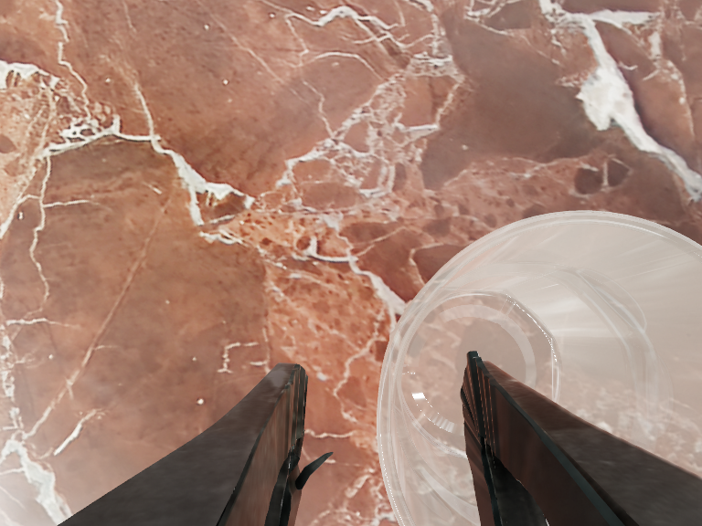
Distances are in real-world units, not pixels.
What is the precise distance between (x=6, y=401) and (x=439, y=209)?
0.174 meters

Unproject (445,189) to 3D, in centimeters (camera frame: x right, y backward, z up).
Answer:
(3.6, -19.1, 2.8)

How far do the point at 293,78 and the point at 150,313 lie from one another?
0.105 meters

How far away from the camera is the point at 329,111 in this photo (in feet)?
0.631

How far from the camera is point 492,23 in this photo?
19.7cm

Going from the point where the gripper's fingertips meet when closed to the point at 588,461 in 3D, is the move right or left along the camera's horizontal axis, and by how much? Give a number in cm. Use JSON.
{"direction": "right", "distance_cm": 1.9}

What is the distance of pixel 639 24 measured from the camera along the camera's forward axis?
199 millimetres

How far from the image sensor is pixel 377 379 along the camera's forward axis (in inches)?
7.20

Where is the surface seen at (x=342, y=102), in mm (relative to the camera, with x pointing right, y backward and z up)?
(-3, -193, 63)

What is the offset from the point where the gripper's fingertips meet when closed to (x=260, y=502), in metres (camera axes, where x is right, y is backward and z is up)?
(-0.018, 0.043, -0.002)

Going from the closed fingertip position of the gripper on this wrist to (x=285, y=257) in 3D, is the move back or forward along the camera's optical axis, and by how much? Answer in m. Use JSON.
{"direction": "forward", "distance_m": 0.087}

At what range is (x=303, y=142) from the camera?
0.627 ft

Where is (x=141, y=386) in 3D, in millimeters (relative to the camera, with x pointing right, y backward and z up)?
(-77, -180, -45)

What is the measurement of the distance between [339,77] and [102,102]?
0.092 metres

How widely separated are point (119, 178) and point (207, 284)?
53 millimetres

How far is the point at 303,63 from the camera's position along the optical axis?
0.194 metres

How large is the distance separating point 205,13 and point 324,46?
0.049 m

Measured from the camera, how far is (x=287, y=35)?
195mm

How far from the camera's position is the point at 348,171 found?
0.190 m

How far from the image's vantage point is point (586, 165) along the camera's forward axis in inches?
7.59

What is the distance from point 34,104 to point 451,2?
6.61 inches

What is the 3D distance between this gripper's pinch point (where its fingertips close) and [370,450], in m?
0.091
